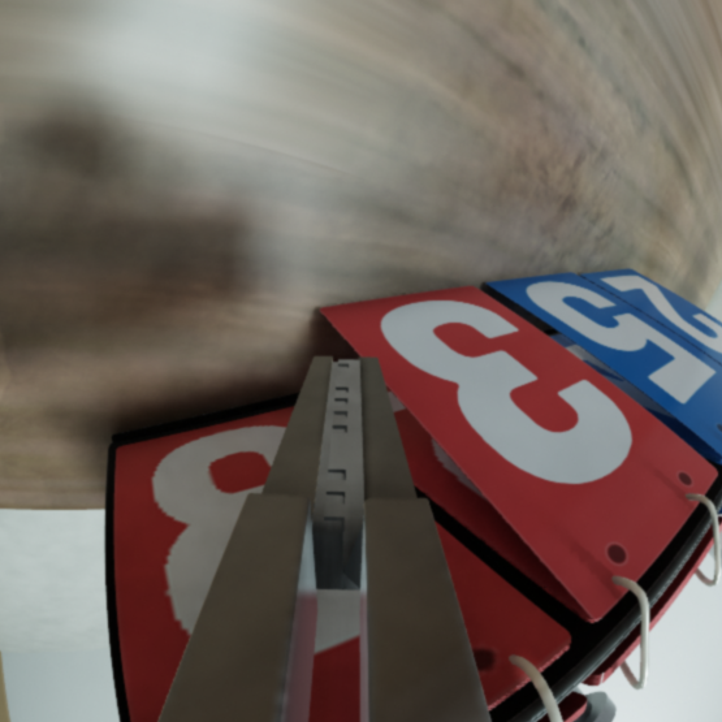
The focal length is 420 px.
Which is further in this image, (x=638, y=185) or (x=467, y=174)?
(x=638, y=185)

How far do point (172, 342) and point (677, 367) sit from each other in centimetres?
21.1

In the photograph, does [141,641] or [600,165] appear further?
[600,165]

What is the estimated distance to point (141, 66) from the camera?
84mm

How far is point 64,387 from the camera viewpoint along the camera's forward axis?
0.127 metres

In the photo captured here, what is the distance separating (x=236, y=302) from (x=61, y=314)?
0.062 m

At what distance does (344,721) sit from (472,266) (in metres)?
0.184

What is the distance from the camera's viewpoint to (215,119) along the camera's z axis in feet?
0.341

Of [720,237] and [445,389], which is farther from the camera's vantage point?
[720,237]

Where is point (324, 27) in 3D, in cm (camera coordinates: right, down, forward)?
(-1.0, -10.2, 10.0)

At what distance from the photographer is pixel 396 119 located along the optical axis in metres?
0.130

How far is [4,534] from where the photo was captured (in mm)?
972

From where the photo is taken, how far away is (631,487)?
3.80 inches

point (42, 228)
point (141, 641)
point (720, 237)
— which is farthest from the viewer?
point (720, 237)

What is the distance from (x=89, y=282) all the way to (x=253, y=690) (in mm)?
131

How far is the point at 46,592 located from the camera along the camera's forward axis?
1227 millimetres

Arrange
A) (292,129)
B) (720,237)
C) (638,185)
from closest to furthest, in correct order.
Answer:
(292,129), (638,185), (720,237)

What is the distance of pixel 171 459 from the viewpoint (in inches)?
5.31

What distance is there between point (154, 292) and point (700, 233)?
0.497 metres

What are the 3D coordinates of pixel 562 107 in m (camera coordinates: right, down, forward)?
(0.098, -0.120, 0.159)

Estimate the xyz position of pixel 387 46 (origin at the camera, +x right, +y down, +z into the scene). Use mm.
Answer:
(10, -104, 112)

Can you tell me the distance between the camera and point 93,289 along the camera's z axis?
115mm

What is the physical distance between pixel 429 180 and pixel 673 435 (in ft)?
0.429
